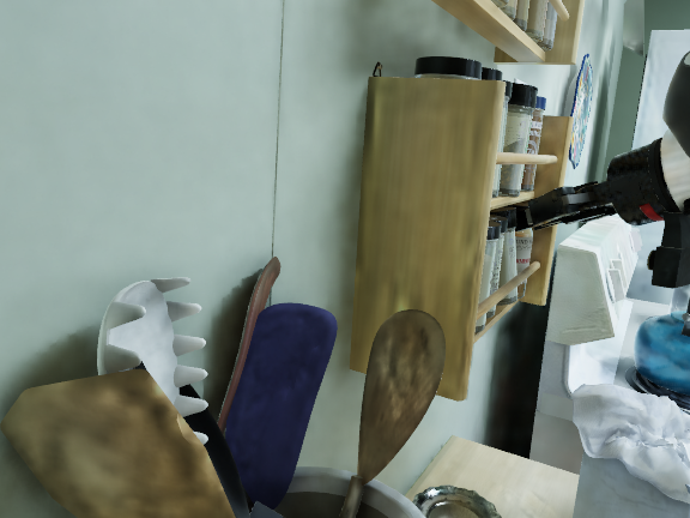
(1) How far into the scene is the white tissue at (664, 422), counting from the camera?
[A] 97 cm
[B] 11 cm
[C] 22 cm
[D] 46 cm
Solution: [D]
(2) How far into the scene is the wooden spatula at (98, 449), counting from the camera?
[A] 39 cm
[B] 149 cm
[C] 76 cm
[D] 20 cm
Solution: [D]
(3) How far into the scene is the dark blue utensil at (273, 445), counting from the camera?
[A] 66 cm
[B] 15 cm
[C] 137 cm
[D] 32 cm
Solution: [D]
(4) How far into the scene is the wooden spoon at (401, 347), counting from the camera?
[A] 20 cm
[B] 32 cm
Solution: [B]
